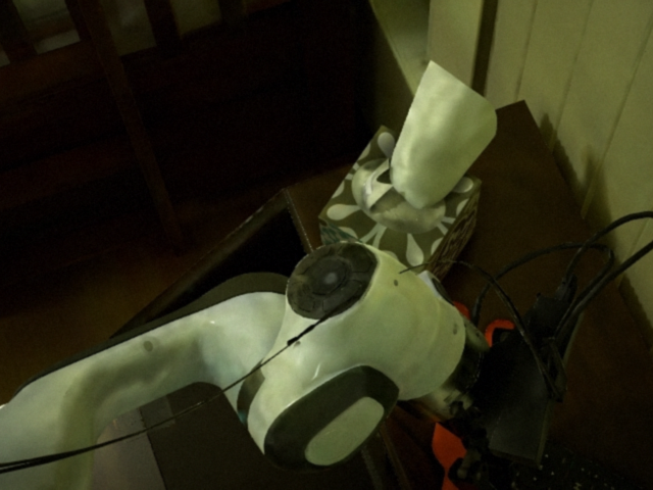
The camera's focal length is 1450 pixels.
[request] What distance is the standing tissue at (436, 130) from the camera at (meters)? Leave out the unit.
[reply] 1.31
[request] What distance is the spot at (437, 134) from the camera at (meters)? Leave out the unit.
[reply] 1.31
[request] What distance is the spot at (522, 275) from the camera at (meters)? Leave out the unit.
[reply] 1.45
[request] What distance is the spot at (13, 256) from the camera at (meters)? Leave out the unit.
[reply] 2.47
[request] What distance is the spot at (480, 140) from the camera at (meters)? Leave out the unit.
[reply] 1.33
[request] What distance is the spot at (290, 405) from the camera at (meters)? Leave out the unit.
[reply] 1.07
